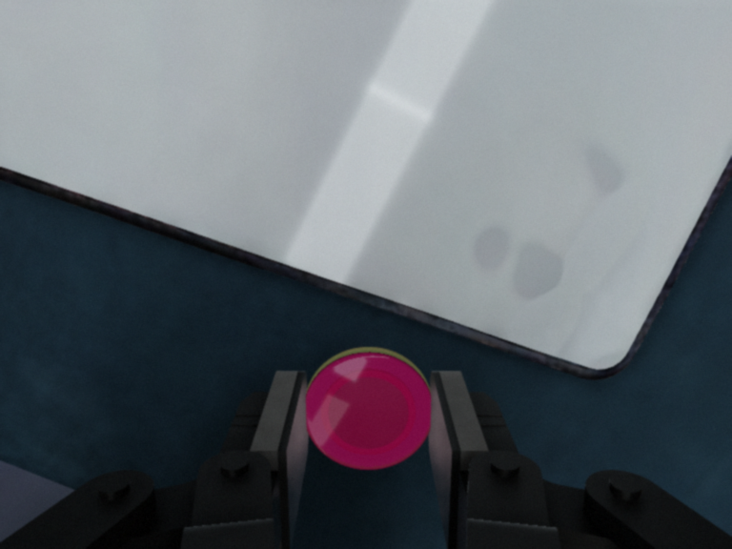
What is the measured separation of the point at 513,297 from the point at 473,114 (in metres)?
0.06

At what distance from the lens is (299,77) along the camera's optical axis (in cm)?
17.5

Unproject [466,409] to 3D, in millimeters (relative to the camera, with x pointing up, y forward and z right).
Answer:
(-27, 132, 20)

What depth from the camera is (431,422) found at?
0.499ft

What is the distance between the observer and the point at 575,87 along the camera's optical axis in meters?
0.17

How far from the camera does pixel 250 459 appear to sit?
113 mm

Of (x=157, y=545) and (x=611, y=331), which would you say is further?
(x=611, y=331)

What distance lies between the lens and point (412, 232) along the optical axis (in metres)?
0.19

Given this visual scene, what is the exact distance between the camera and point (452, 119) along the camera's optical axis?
178mm

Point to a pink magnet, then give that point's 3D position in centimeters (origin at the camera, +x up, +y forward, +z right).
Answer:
(368, 412), at (-3.2, 15.2, 0.1)

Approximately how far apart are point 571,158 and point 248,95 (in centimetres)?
9.0

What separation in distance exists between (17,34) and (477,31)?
0.12 m

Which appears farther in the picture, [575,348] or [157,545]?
[575,348]

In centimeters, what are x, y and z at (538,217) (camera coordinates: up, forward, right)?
(1.6, 18.6, 4.9)

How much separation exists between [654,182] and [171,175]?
13.5cm

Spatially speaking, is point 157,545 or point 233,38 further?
point 233,38

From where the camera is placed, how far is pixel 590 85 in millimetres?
175

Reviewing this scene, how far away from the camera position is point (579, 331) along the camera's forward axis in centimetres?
19.6
